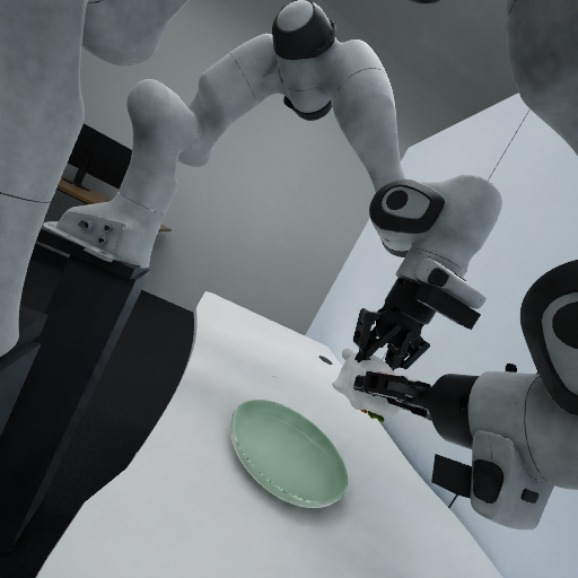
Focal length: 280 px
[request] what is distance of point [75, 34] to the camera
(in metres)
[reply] 0.183 metres
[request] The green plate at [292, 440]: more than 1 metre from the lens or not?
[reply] no
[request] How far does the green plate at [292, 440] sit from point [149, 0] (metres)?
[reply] 0.579 metres
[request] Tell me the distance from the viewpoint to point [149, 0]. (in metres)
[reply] 0.233 metres
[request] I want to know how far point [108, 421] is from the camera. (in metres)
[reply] 1.270 metres
